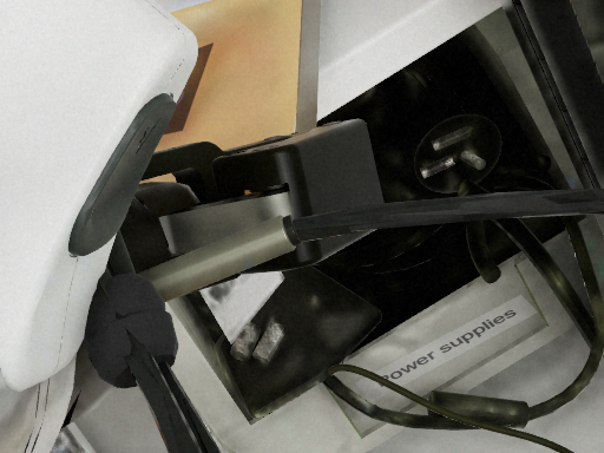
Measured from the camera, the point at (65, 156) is 0.306 m away.
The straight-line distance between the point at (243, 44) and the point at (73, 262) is 0.224 m.
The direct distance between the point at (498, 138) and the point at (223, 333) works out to 0.154 m.
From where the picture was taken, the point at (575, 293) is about 0.785 m away.
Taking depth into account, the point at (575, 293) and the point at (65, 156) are 0.506 m apart.
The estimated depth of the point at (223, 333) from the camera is 0.812 m.
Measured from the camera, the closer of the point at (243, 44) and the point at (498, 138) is the point at (243, 44).
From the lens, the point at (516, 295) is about 0.797 m away.
